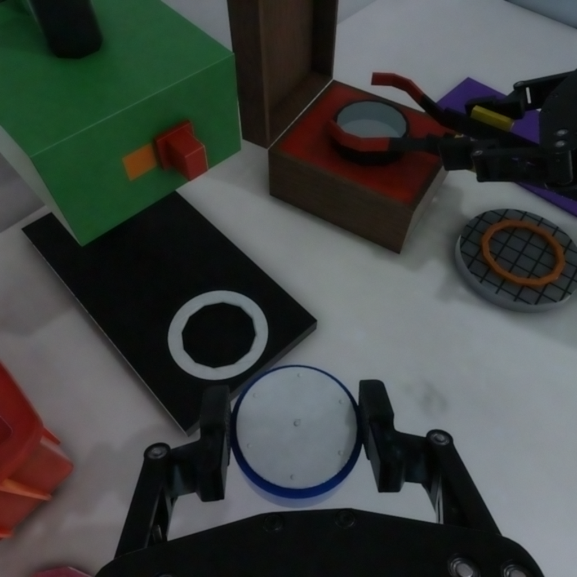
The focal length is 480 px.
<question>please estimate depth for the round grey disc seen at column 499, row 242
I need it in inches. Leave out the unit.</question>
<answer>13.3</answer>
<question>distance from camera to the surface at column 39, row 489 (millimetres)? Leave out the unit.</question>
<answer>244</answer>
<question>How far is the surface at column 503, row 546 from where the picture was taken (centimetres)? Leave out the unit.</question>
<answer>10.0</answer>
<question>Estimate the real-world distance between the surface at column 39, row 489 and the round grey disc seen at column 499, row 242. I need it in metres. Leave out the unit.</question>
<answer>0.323</answer>
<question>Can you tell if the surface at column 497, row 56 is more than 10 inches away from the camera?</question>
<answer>yes</answer>
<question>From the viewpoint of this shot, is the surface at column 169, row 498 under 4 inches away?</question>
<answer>no</answer>
